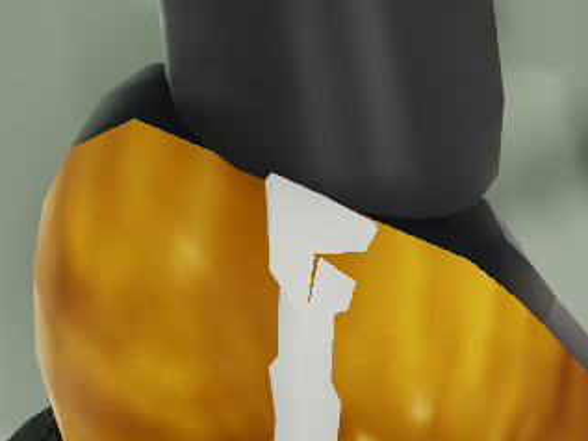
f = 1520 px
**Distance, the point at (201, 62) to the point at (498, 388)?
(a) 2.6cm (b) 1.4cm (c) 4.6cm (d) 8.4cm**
(a)

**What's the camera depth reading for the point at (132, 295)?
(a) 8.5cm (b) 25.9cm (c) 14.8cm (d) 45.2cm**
(a)

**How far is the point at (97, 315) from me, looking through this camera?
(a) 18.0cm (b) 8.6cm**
(b)

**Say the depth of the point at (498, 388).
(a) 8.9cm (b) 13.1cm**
(a)

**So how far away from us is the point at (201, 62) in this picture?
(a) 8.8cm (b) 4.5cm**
(a)

